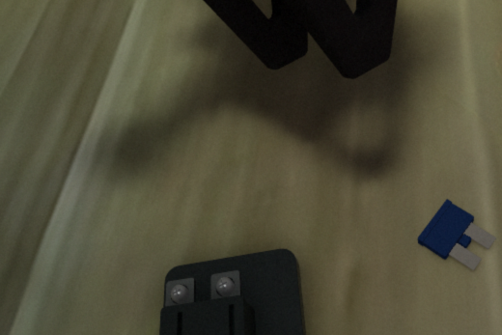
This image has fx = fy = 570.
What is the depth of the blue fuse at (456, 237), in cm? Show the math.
Actual span ≈ 1.8 cm
Endpoints: (442, 258), (472, 215)
Span in the image = √((472 − 442)² + (258 − 215)²) = 52 px
Depth = focal length × actual span / span in the image = 570 × 1.8 / 52 = 19.7 cm
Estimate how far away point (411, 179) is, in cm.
20.6
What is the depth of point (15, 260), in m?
0.231
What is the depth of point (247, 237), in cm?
21.0
